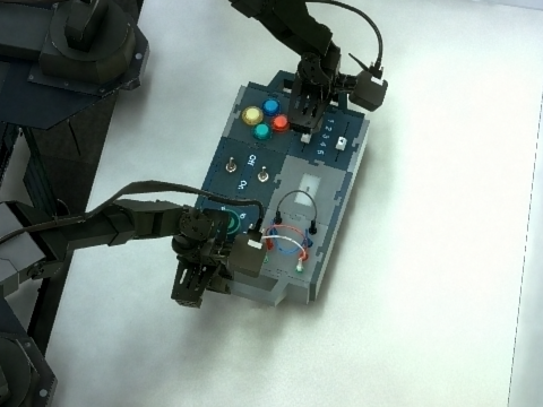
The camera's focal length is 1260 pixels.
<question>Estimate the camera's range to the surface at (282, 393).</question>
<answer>The range from the camera to the surface at (282, 393) is 6.3 ft.</answer>
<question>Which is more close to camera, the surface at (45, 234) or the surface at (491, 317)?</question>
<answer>Out of the surface at (45, 234) and the surface at (491, 317), closest to the camera is the surface at (45, 234).</answer>
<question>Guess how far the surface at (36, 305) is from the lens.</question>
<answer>Looking through the camera, the surface at (36, 305) is about 8.3 ft away.</answer>
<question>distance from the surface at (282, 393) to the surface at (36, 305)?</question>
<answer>Measured point to point, the surface at (282, 393) and the surface at (36, 305) are 2.6 ft apart.</answer>
